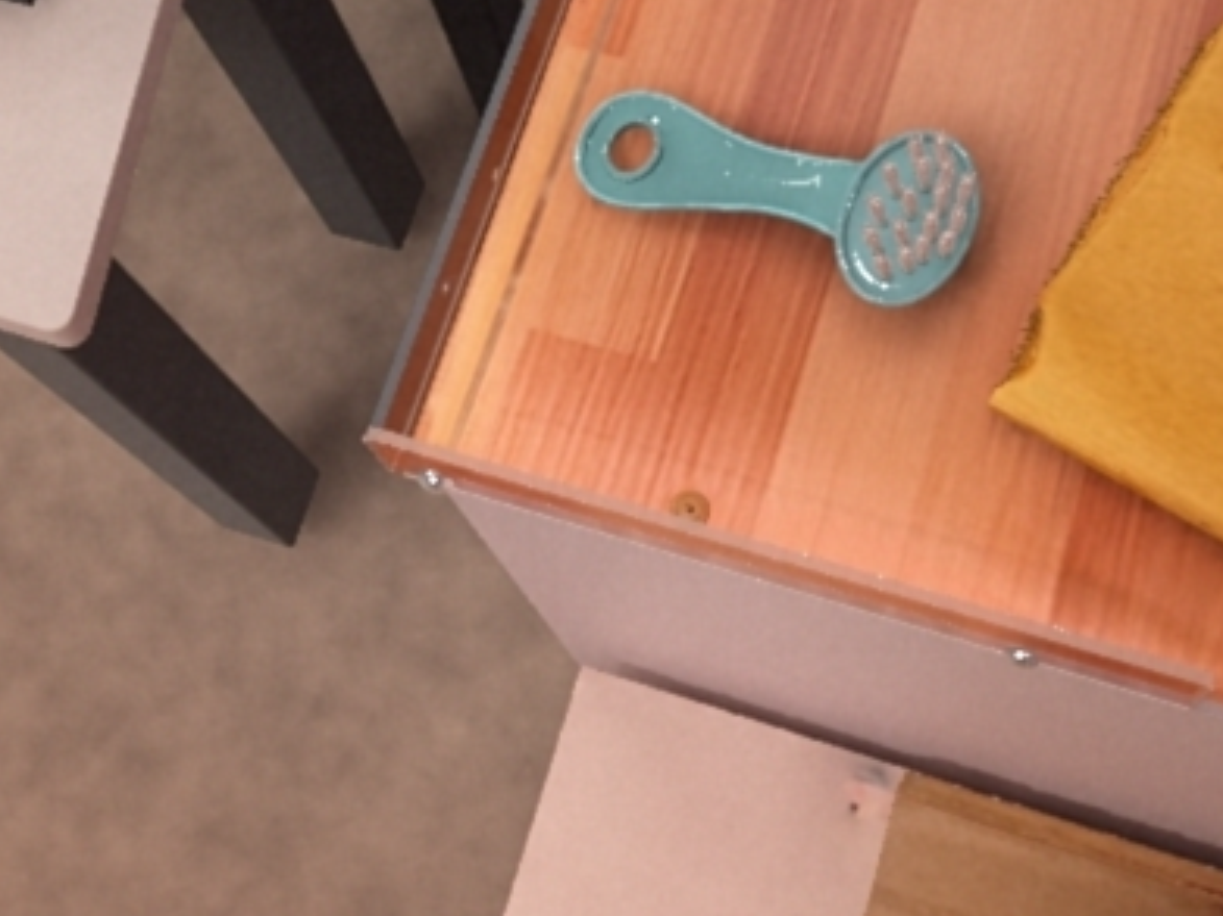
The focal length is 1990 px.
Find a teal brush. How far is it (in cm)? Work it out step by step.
Location: (886, 217)
Edges: (578, 172), (975, 227)
Size in pixels = √((975 - 578)² + (227 - 172)²) = 401 px
Real size ≈ 9.2 cm
Distance = focal length · real size / size in pixels = 1990 · 9.2 / 401 = 45.7 cm
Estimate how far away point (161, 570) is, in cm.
95.1
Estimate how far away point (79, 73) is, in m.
0.507
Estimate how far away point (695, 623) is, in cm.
52.9
